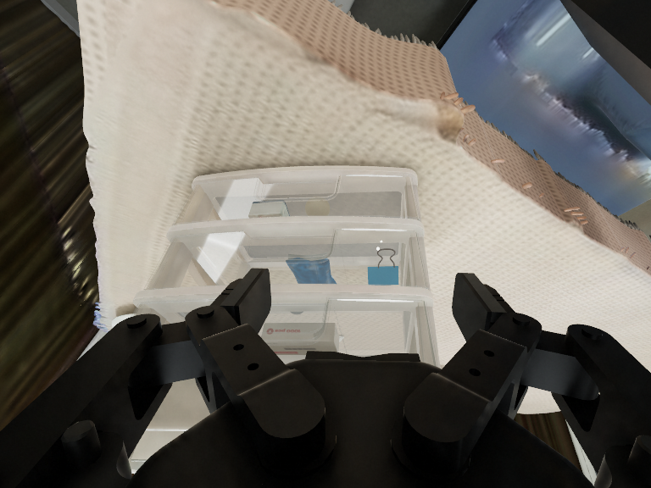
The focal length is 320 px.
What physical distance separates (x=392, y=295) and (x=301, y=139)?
15.4 centimetres

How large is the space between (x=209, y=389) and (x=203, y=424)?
0.02 metres

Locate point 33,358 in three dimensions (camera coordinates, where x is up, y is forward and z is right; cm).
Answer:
(-21.9, 67.0, -54.9)

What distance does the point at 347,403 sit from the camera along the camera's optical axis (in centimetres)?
7.0

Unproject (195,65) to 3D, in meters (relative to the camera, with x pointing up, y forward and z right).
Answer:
(0.126, 0.235, -0.089)

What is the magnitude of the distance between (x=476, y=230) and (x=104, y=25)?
1.169 feet

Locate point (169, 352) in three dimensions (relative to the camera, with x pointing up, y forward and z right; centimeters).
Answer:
(-3.3, 10.2, -4.6)

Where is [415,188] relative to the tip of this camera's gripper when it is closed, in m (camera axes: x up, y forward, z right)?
(0.070, 0.132, 0.066)

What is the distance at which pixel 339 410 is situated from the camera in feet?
0.22

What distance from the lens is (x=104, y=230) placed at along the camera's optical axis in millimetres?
405

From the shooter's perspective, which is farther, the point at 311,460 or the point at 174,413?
the point at 174,413

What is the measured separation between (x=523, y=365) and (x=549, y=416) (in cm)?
163.4

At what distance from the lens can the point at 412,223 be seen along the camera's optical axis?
24.1 cm

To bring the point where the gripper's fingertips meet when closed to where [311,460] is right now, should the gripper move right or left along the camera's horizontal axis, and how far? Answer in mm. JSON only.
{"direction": "left", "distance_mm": 21}

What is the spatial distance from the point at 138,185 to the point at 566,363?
1.215 ft

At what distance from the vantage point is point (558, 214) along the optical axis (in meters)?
0.32

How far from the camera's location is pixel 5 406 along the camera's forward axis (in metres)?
0.64

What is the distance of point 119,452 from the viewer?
0.07 meters

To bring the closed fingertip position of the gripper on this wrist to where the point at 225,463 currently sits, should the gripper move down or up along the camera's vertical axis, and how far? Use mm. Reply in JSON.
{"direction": "down", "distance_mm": 20}

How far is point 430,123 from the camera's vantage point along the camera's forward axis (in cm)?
25.0

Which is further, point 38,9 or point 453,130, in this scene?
point 38,9

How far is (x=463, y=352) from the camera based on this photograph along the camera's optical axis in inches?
2.95

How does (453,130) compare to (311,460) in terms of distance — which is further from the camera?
(453,130)

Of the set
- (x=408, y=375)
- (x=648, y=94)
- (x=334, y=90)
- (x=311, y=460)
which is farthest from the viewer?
(x=648, y=94)

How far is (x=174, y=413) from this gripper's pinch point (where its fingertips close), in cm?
13.1

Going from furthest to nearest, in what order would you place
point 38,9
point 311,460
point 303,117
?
point 38,9 → point 303,117 → point 311,460

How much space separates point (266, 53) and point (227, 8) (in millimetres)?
32
